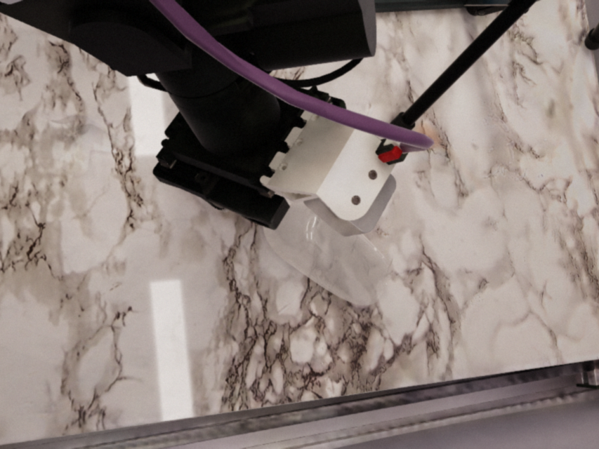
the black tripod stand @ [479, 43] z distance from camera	51.1 cm.
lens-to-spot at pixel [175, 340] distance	51.2 cm.
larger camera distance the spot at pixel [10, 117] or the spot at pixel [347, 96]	The spot at pixel [347, 96].
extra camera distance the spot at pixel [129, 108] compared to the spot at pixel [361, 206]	16.2 cm.
